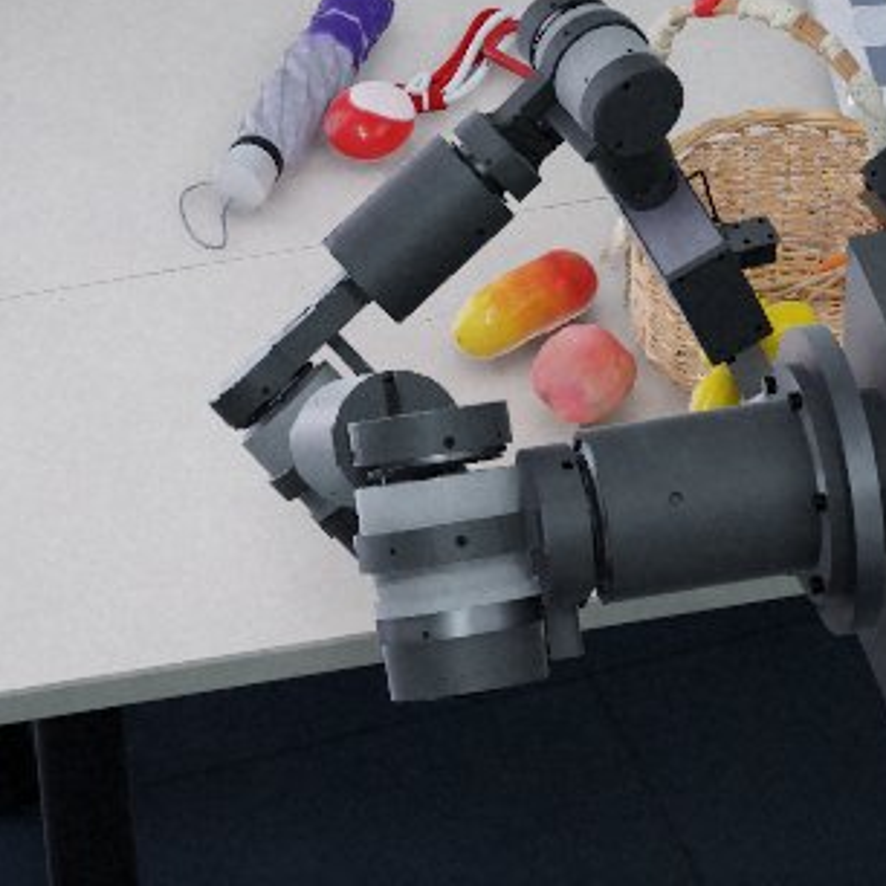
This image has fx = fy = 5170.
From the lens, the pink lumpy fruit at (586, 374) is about 11 feet away.
